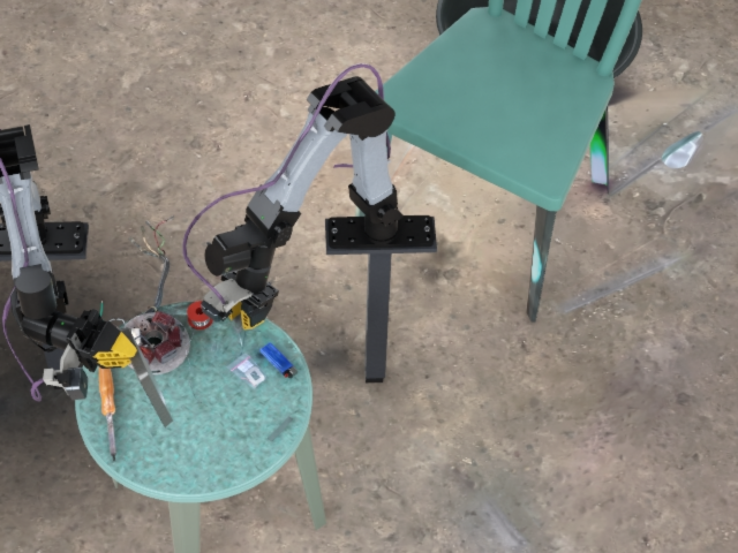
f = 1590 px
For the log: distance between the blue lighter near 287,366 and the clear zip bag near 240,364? 9 cm
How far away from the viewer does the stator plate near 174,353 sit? 283 cm
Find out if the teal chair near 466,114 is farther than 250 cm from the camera Yes
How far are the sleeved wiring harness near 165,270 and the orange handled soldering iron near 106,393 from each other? 30 cm
